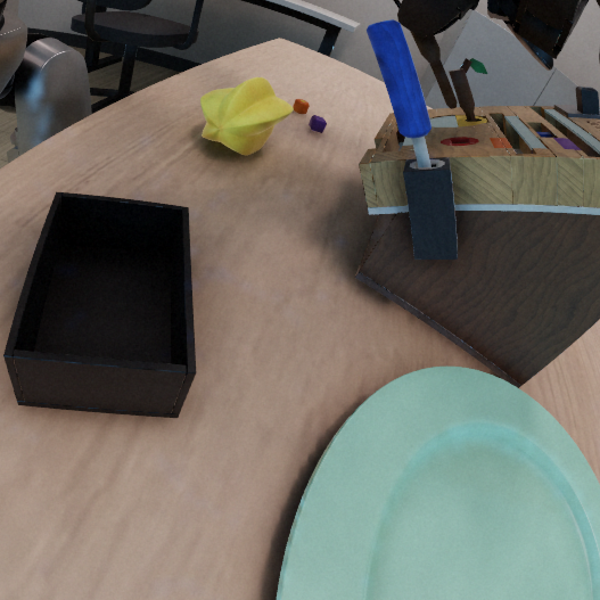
Operator: Checking: how far is the spot at (191, 109) from my camera right now? In mm, please.
Robot: 341 mm
Operator: camera to the plate near (421, 555) longer than camera to the yellow starfruit near (247, 125)?
Robot: no
Operator: Distance of the tub near (125, 327) from camera < 60 mm?
Robot: no
